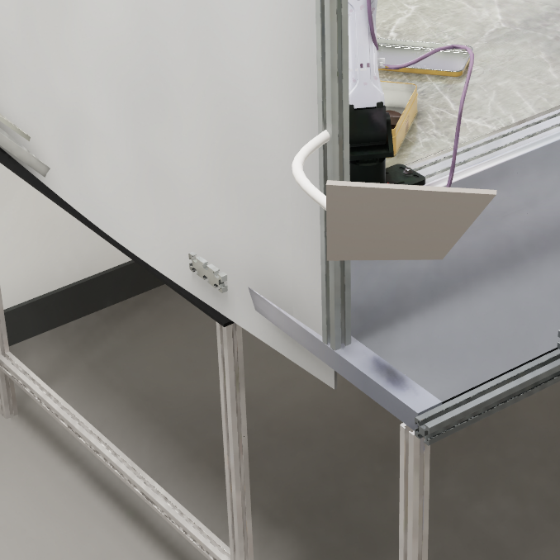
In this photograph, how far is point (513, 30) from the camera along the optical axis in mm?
3271

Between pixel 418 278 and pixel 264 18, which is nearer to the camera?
pixel 264 18

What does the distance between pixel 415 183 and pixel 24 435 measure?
1170 millimetres

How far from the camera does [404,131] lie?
2.88m

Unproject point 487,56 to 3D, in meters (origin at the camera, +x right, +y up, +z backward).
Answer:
(0.389, 0.418, -3.173)

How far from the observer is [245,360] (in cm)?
368.6

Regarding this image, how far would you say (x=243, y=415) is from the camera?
8.845ft

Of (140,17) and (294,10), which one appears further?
(140,17)

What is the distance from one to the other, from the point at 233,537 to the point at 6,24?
3.148 ft

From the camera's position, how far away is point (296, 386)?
3594mm

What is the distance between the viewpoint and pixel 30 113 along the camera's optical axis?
2.92 metres

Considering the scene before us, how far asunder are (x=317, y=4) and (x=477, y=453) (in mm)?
1496

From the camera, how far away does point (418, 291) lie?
2.47 m

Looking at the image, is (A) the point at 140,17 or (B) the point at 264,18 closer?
(B) the point at 264,18

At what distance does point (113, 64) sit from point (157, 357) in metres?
1.21

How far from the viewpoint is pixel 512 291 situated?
8.083ft

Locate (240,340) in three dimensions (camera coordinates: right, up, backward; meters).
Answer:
(-0.061, -0.095, -2.623)

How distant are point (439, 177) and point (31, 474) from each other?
111.3 cm

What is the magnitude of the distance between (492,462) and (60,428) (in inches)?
35.11

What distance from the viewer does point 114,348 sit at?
12.282 ft

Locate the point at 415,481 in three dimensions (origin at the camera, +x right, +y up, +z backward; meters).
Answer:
(0.182, -0.272, -2.273)
